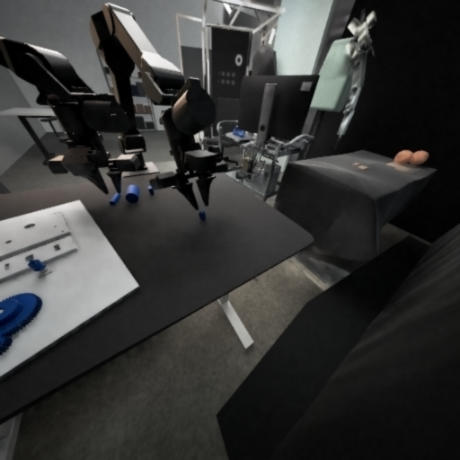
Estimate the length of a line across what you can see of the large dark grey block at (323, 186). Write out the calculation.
Physical size ≈ 66.9 cm
Edges: (288, 162), (381, 227)
Apparent size = sqrt((381 - 288)^2 + (227 - 162)^2) = 113 px
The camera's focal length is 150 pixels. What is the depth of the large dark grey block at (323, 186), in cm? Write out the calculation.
Distance = focal length * physical size / apparent size = 150 * 66.9 / 113 = 88.8 cm
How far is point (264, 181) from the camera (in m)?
1.346
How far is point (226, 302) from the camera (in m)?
1.057
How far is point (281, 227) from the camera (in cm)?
42.3
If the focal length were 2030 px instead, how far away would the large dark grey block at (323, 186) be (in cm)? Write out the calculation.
Distance = focal length * physical size / apparent size = 2030 * 66.9 / 113 = 1201.8 cm
